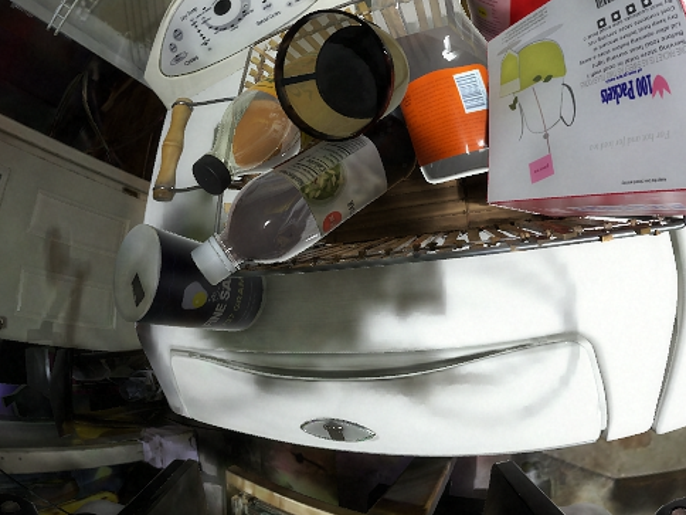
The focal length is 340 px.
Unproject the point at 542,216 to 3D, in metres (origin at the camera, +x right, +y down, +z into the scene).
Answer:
(0.157, -0.031, 0.232)

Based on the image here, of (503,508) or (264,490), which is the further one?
(264,490)

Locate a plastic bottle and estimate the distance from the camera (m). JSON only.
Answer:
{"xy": [299, 220], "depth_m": 0.224}

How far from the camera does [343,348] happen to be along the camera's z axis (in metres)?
0.302

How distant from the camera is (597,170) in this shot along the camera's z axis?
116 mm

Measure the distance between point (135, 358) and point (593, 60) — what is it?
203.2 centimetres

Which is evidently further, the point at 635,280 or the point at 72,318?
the point at 72,318

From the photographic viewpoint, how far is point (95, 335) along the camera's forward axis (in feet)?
4.225

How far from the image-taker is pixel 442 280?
270 mm

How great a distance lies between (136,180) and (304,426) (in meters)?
1.765

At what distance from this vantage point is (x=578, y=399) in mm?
231

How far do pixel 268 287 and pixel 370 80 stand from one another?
0.227 metres

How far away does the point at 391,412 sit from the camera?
0.993 ft

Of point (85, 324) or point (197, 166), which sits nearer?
point (197, 166)

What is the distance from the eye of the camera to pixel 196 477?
0.250 ft

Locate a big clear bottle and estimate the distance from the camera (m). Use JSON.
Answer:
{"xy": [440, 58], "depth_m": 0.201}

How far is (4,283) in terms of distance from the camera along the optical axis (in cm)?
89.5

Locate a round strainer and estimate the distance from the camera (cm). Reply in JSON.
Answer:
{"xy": [359, 85], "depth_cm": 23.5}

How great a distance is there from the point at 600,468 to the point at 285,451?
1245mm

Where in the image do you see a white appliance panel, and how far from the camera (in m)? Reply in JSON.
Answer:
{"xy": [556, 388], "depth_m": 0.237}

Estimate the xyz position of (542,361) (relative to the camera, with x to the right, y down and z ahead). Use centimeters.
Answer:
(16.3, 8.7, 23.5)
